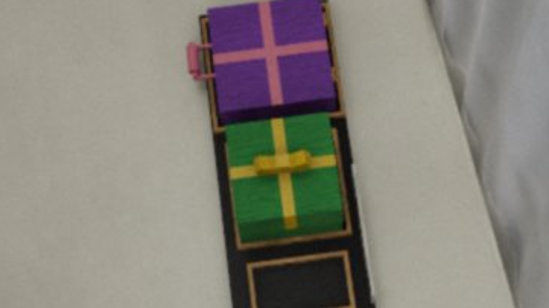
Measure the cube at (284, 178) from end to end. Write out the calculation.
Physical size ≈ 9.5 cm
Endpoints: (276, 118), (291, 229)
Size in pixels = sqrt((291 - 276)^2 + (229 - 118)^2) = 112 px
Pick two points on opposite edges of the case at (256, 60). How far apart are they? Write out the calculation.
Physical size ≈ 12.6 cm
Endpoints: (188, 70), (328, 51)
Size in pixels = sqrt((328 - 188)^2 + (70 - 51)^2) = 141 px
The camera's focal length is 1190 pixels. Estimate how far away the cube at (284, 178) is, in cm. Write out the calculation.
Distance = focal length * physical size / size in pixels = 1190 * 9.5 / 112 = 100.9 cm
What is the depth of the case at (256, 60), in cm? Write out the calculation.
Distance = focal length * physical size / size in pixels = 1190 * 12.6 / 141 = 106.3 cm
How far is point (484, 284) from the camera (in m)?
1.036
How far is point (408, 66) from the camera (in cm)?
110.4
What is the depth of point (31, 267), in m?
1.045
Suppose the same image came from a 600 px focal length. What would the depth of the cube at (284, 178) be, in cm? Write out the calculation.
Distance = focal length * physical size / size in pixels = 600 * 9.5 / 112 = 50.9 cm
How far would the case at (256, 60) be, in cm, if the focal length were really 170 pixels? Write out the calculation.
Distance = focal length * physical size / size in pixels = 170 * 12.6 / 141 = 15.2 cm
